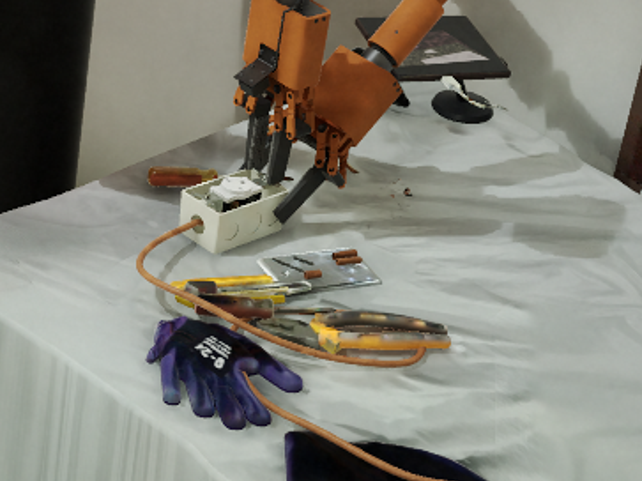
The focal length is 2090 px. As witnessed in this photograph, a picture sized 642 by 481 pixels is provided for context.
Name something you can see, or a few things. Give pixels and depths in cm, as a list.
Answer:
- metal plate [324,262]: 218.3 cm

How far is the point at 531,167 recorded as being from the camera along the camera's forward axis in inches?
96.71

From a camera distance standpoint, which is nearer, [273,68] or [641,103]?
[273,68]

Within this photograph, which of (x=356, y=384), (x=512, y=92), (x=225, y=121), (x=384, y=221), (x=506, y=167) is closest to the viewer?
(x=356, y=384)

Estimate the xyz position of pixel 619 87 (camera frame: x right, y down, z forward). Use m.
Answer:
(0.361, -0.185, 2.528)

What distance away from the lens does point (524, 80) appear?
2.62 m

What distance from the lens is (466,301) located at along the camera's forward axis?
2.17 meters

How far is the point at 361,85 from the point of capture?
88.00 inches

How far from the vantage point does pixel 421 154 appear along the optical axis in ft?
8.01

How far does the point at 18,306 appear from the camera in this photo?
203.3 cm

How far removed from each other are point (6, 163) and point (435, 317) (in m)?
0.65

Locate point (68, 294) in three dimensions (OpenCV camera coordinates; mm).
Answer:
(-249, 53, 2065)

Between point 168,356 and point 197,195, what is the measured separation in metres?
0.25

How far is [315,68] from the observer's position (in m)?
2.13

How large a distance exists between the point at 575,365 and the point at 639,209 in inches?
14.44

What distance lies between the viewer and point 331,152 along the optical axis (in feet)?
7.26

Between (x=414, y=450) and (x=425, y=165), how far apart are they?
22.94 inches
